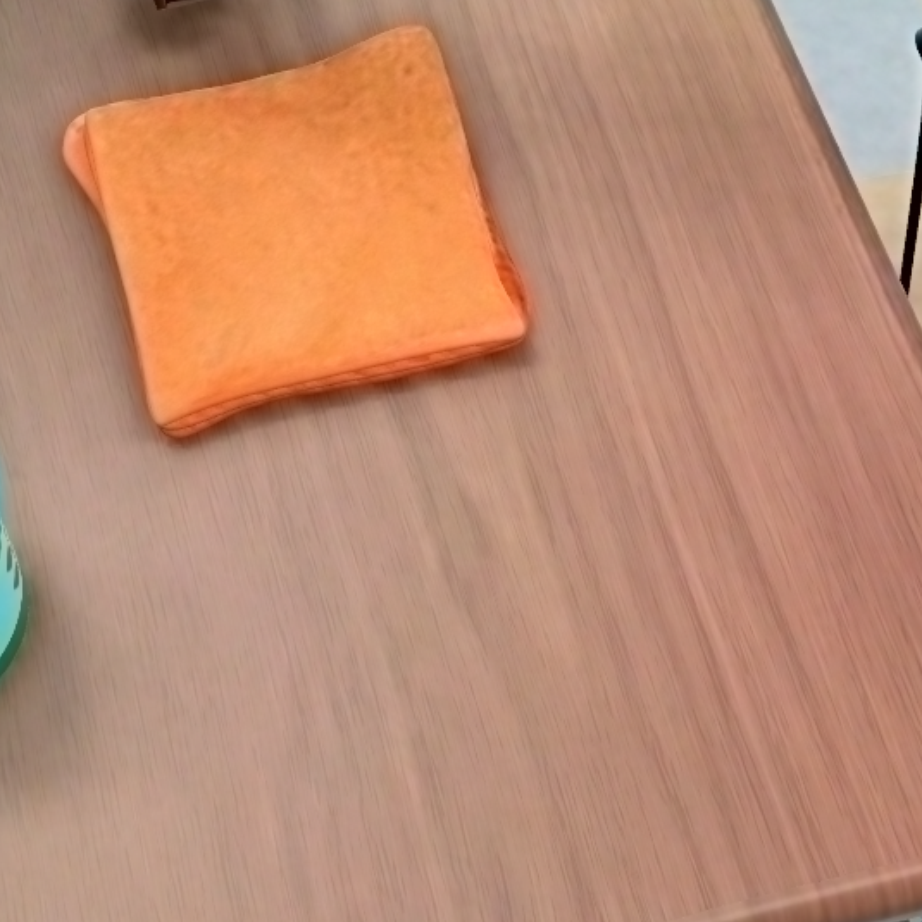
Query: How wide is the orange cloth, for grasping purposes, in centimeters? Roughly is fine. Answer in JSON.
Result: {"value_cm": 10}
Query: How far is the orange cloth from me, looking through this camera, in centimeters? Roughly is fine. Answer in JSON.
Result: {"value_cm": 54}
